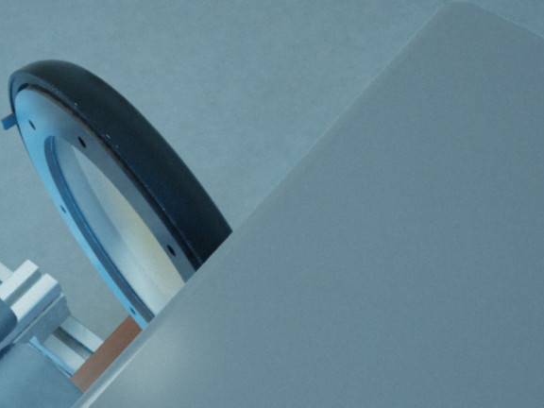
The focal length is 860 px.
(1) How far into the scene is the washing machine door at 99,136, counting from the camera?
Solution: It's 42 cm away.
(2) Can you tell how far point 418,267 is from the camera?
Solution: 20 cm from the camera.
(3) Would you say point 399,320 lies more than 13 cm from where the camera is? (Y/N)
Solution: Y.
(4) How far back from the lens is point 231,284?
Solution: 20 cm or so.
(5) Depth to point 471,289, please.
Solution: Its depth is about 20 cm.
